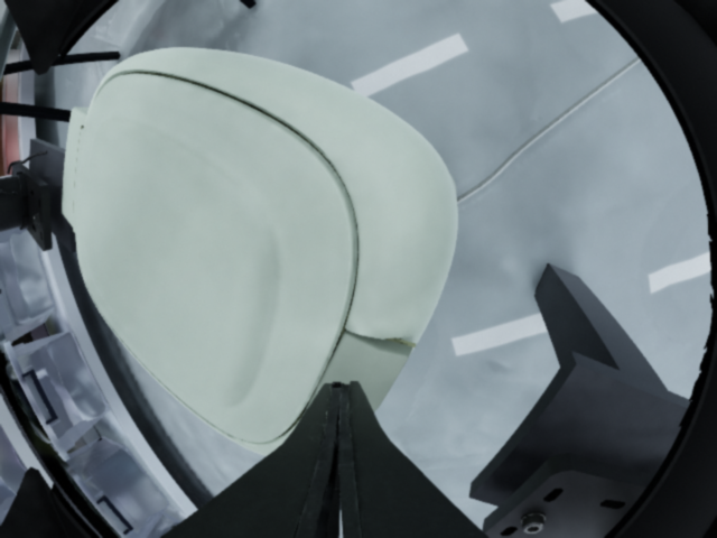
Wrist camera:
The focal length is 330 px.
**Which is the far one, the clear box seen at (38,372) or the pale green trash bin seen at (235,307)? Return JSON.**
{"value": "clear box"}

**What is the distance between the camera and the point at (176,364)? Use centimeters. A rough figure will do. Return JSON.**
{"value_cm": 16}

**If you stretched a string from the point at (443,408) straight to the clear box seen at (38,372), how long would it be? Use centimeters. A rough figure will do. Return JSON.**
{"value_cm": 120}

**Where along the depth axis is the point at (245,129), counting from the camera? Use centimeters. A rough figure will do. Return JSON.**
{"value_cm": 11}

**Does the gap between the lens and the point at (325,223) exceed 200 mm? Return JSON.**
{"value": false}

